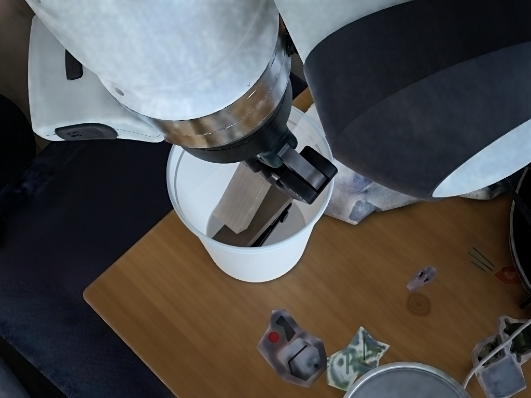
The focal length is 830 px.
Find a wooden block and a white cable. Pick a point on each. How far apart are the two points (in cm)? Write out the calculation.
Wooden block: at (236, 198), depth ≈ 60.4 cm
White cable: at (497, 349), depth ≈ 65.2 cm
Gap across the image ≈ 23.5 cm
Depth gap = 65.2 − 60.4 = 4.8 cm
Total distance = √(gap across the image² + depth gap²) = √(23.5² + 4.8²) = 24.0 cm
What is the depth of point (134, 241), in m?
1.258
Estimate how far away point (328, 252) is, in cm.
68.8
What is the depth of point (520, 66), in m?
0.245
